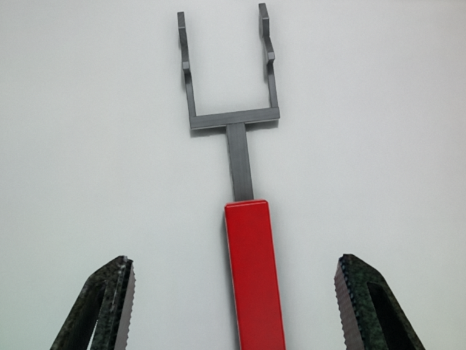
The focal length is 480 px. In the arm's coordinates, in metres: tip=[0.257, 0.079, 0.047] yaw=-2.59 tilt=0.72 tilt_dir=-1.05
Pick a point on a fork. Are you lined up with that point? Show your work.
Fork: pixel (246, 242)
Going straight down, the gripper lands at: (230, 238)
Gap right in the image ~ 0.006 m
Gap up in the image ~ -0.001 m
Image right, in the arm's axes = (cos(yaw), sin(yaw)) = (cos(-2.59), sin(-2.59)) = (-0.852, -0.524)
Image up, in the arm's axes = (-sin(yaw), cos(yaw)) = (0.524, -0.852)
Move = gap right * image right + gap up * image up = 0.006 * (-0.852, -0.524) + (-0.001) * (0.524, -0.852) = (-0.006, -0.002) m
Target = tip + move = (0.257, 0.079) + (-0.006, -0.002) = (0.251, 0.077) m
Distance to move = sqrt((-0.006)**2 + (-0.002)**2) = 0.006 m
Lined up (within 0.02 m)? 0.006 < 0.02, so yes
